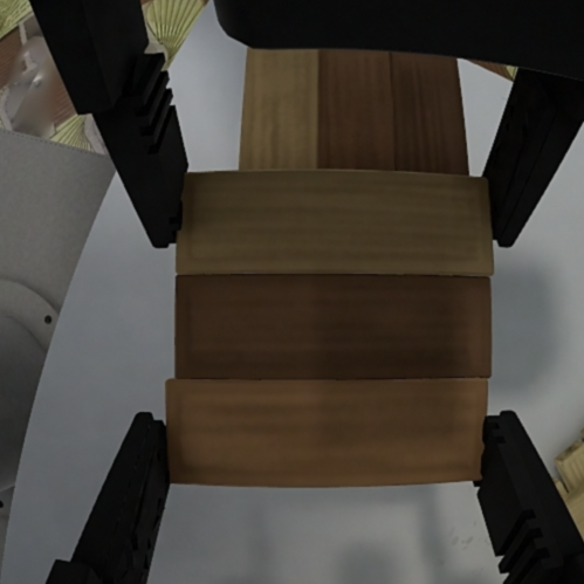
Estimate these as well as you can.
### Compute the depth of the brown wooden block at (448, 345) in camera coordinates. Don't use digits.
ninety millimetres

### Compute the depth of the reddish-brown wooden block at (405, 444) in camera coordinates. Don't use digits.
eighty-six millimetres

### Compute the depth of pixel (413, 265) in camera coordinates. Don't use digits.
ninety-one millimetres

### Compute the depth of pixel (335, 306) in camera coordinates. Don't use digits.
ninety-two millimetres

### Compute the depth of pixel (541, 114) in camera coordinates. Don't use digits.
sixty-seven millimetres

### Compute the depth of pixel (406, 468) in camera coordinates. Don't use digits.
eighty-six millimetres

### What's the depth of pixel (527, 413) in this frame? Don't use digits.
one hundred ninety-one millimetres

